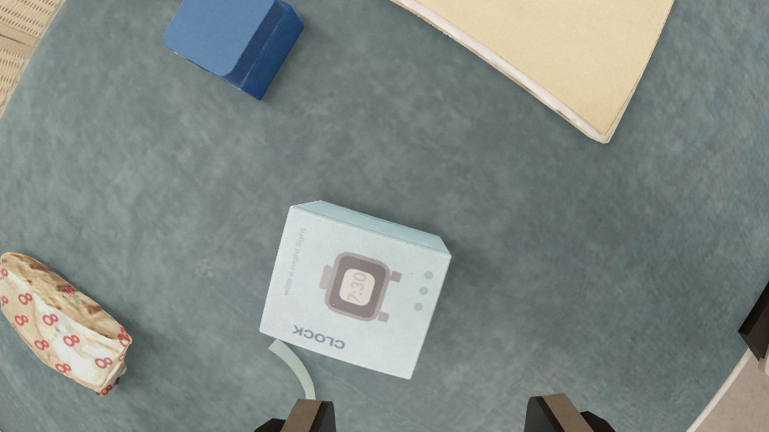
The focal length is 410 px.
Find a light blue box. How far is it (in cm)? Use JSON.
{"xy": [363, 261], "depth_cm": 19.1}
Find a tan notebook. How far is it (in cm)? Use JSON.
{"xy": [560, 38], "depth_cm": 25.9}
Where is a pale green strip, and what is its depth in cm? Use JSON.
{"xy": [278, 350], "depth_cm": 24.7}
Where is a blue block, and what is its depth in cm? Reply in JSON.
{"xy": [206, 26], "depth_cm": 21.1}
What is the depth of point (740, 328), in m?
0.255
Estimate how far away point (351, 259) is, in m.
0.191
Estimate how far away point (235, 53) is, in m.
0.210
